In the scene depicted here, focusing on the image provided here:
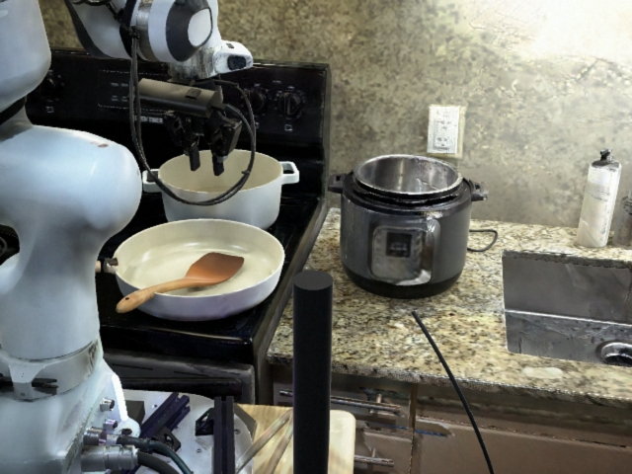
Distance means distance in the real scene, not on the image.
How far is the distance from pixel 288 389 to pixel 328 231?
0.479 metres

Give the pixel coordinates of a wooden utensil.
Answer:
(225, 268)

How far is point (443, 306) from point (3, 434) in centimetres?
80.6

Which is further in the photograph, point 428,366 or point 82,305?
point 428,366

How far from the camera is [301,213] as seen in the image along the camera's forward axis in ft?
5.207

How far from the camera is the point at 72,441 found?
819 mm

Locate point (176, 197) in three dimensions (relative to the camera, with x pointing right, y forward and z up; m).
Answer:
(-0.198, 1.064, 0.055)

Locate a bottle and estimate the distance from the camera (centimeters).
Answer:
(594, 213), 155.3 centimeters

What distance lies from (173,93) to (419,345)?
56.9 cm

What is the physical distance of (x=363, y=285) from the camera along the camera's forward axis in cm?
140.2

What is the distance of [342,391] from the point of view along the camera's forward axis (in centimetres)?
127.4

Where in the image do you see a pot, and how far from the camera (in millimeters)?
[406,181], 1500 millimeters

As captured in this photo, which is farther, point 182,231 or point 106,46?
point 182,231

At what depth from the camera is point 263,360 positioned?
124.3 cm

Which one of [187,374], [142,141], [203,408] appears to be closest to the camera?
[203,408]

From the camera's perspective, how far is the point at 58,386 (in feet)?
2.715

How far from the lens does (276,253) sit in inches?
52.43

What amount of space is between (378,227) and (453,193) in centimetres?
15.2

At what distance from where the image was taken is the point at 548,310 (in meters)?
1.630

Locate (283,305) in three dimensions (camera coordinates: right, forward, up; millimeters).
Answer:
(-59, 1377, -126)
